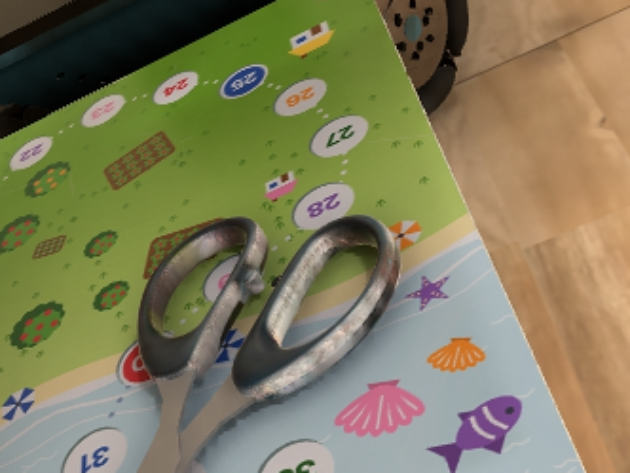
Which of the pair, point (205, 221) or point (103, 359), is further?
point (205, 221)

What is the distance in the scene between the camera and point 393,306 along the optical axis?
284 millimetres

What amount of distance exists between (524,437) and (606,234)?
18.48 inches

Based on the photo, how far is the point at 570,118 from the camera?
78.0 cm

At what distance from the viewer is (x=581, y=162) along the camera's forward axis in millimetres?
742

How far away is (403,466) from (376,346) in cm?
4.0

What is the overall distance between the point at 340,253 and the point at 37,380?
0.102 meters

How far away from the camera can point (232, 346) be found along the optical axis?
0.300m

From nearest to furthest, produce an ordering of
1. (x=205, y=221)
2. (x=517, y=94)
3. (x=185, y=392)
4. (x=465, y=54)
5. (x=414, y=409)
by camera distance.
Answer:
(x=414, y=409) < (x=185, y=392) < (x=205, y=221) < (x=517, y=94) < (x=465, y=54)

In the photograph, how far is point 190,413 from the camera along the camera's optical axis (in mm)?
288

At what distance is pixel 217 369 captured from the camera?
0.296 metres

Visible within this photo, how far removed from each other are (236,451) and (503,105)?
1.964 feet

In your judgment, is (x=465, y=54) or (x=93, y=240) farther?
(x=465, y=54)

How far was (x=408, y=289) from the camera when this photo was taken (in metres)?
0.286

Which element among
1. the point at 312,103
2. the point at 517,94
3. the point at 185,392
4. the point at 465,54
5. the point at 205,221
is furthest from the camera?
the point at 465,54

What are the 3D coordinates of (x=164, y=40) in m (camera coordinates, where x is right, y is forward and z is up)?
(-0.120, 0.852, 0.155)

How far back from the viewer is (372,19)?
39.8 cm

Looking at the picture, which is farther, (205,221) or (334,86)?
(334,86)

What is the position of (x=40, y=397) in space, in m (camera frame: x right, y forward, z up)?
(-0.083, 0.321, -0.049)

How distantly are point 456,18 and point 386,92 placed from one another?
508mm

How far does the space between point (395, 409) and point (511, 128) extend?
0.571m

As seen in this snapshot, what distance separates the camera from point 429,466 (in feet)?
0.794

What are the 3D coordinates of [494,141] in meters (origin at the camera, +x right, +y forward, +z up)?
(0.132, 0.799, 0.070)
